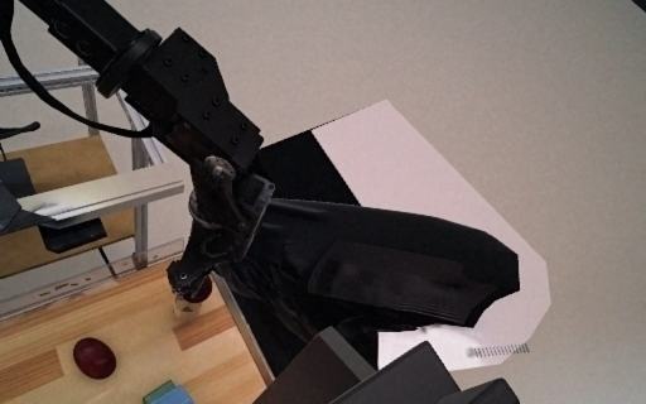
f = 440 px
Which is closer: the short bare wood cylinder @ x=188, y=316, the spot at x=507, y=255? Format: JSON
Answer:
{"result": "short bare wood cylinder @ x=188, y=316"}
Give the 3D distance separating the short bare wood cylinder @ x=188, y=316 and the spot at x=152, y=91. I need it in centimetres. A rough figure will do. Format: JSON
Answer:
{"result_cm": 30}
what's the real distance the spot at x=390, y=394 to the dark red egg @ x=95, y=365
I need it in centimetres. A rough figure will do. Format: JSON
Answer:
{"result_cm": 39}
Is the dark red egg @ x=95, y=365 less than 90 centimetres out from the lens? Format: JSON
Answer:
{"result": true}
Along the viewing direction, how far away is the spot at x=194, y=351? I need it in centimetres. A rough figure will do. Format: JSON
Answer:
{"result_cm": 48}
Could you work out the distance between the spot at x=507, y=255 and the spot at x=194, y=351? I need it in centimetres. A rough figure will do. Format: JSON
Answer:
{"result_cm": 54}
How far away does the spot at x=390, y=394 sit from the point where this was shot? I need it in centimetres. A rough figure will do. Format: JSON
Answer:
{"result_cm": 15}
